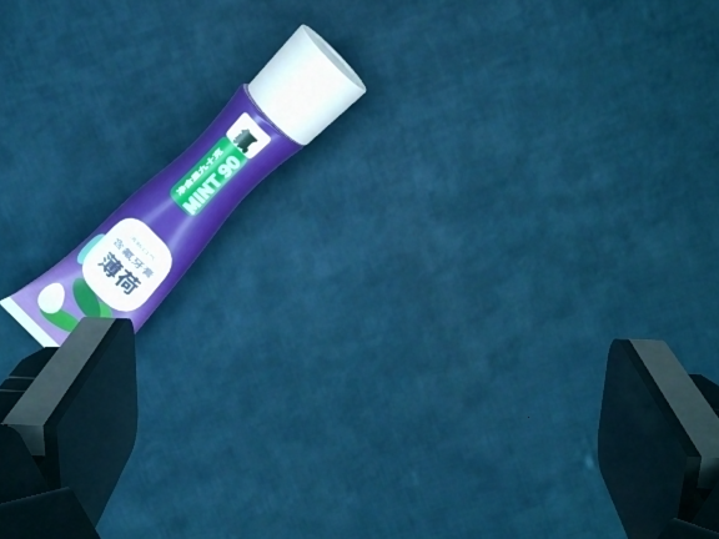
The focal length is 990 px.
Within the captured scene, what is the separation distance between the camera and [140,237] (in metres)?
0.37

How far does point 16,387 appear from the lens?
0.13 m

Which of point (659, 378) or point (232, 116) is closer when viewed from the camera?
point (659, 378)

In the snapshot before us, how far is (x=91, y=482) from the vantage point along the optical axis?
0.425 feet

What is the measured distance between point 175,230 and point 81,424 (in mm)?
245

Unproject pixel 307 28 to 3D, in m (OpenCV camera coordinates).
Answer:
(-0.019, -0.088, 0.360)

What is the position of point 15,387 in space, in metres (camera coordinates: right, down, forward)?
(-0.046, 0.016, 0.131)

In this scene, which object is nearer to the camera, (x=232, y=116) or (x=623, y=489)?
(x=623, y=489)

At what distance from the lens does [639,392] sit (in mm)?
133

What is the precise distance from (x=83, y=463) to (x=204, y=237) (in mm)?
249

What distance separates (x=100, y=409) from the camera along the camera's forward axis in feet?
0.43

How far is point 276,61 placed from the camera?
1.152 feet

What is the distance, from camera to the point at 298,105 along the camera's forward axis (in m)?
0.35

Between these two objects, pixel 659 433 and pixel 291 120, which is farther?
pixel 291 120

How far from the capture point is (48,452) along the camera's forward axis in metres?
0.12

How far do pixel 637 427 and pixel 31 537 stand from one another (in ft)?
0.27

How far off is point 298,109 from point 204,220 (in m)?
0.06
